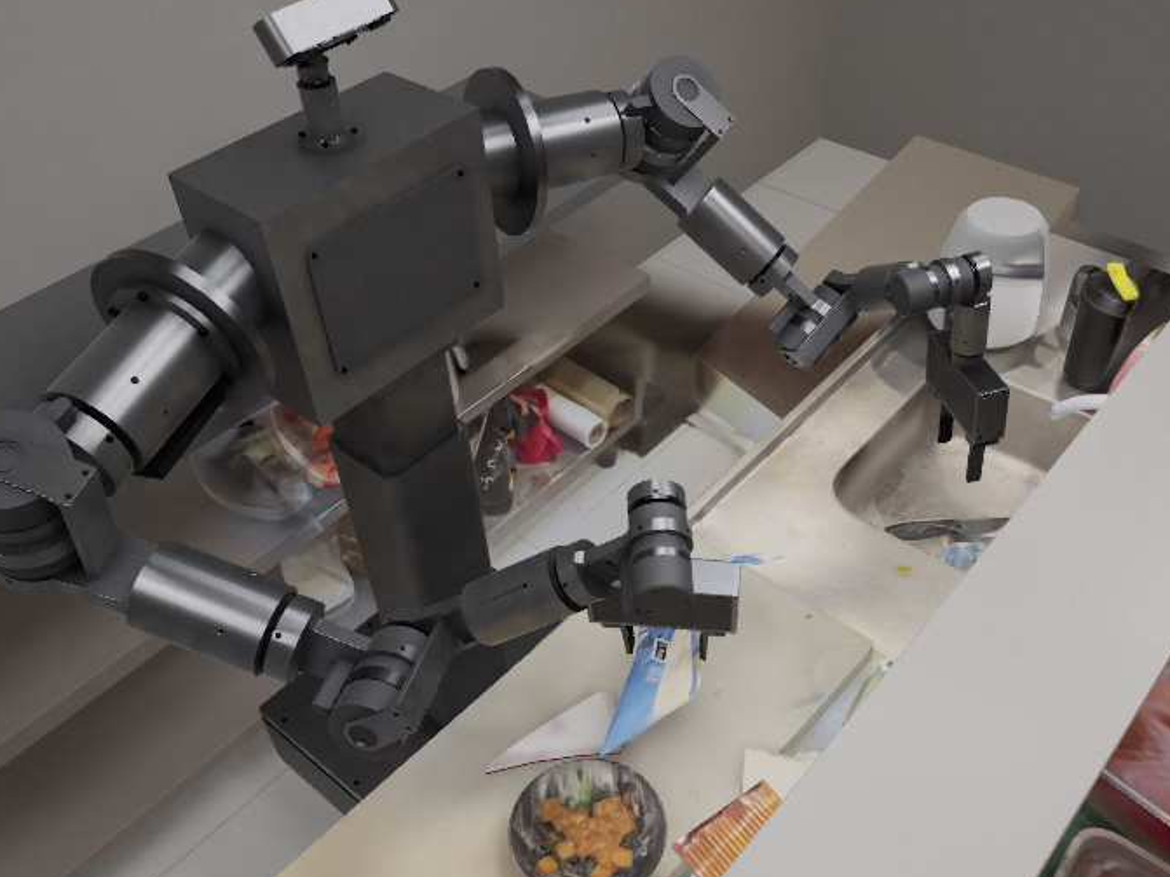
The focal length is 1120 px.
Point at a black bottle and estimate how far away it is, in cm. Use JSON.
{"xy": [1097, 321], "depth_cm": 177.2}
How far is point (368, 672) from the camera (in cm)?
110.2
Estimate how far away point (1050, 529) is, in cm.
80.5
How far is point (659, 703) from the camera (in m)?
1.270
